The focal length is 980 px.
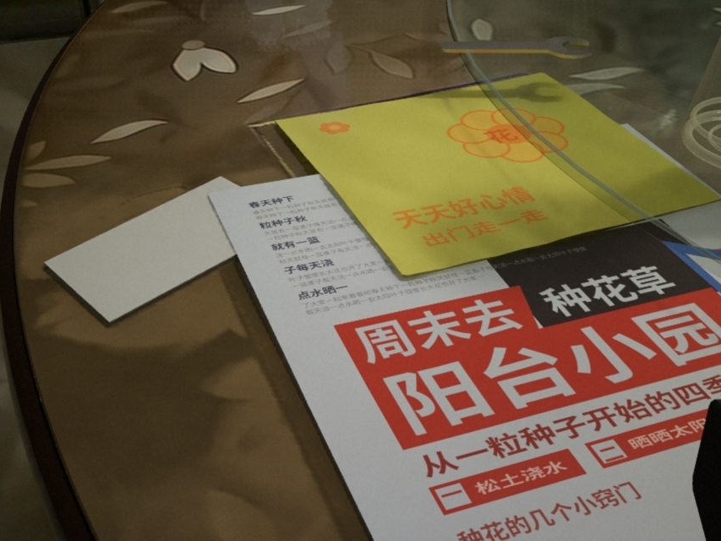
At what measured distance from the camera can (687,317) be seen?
357 mm

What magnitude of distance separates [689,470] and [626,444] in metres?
0.020

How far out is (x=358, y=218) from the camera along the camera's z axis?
0.405 meters

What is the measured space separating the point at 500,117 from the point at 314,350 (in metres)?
0.203

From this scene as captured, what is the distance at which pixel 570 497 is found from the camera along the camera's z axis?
0.285m

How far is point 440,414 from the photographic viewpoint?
314 mm

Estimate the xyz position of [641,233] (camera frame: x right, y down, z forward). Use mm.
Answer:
(117, -15, 404)

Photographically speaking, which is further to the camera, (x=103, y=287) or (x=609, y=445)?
(x=103, y=287)

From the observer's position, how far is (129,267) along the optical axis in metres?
0.379

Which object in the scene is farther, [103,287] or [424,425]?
[103,287]

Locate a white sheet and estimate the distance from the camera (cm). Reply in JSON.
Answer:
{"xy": [148, 253], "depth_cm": 38.7}

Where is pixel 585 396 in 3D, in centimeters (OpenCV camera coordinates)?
(7.4, 4.1, 32.2)

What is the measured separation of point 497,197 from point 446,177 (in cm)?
2.7

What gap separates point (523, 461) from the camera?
29.7 cm

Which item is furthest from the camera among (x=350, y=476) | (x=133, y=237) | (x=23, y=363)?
(x=133, y=237)

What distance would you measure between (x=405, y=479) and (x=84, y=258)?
0.548ft

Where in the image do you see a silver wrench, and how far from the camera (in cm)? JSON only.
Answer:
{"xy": [557, 46], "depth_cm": 50.2}

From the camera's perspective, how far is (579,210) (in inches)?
16.38

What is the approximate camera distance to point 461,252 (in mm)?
387
